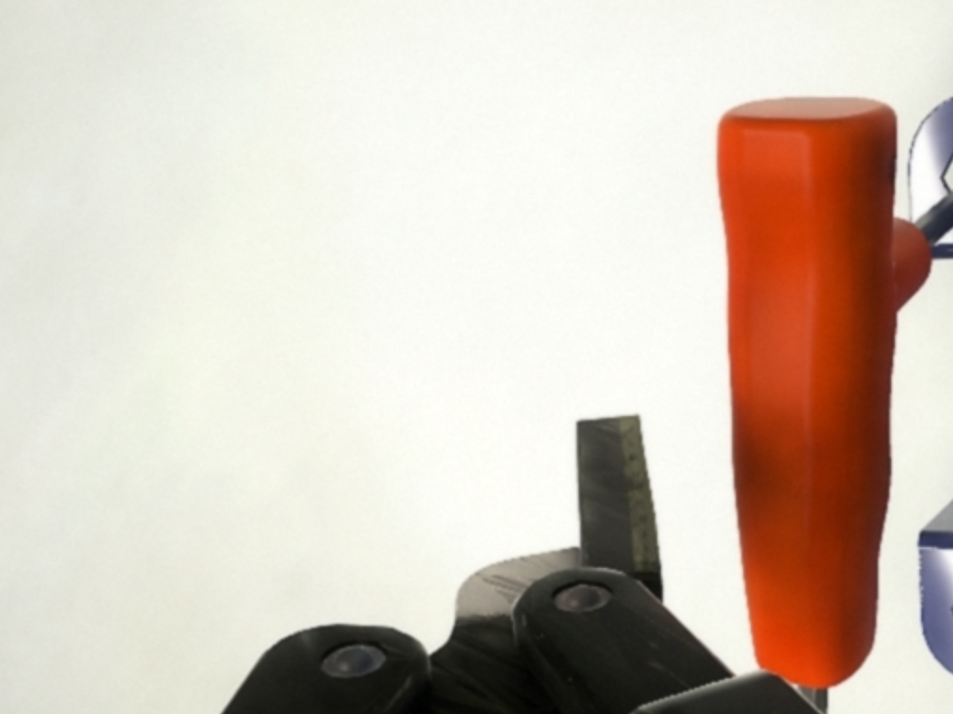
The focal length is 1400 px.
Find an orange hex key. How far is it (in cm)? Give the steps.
Location: (824, 315)
Edges: (741, 564), (880, 101)
Size in the image = √((880 − 741)² + (564 − 101)²) = 483 px
Actual size ≈ 5.7 cm
Depth = focal length × actual size ÷ size in the image = 1400 × 5.7 ÷ 483 = 16.5 cm
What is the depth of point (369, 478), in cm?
37.8
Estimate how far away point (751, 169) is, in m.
0.151
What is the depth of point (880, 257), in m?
0.158
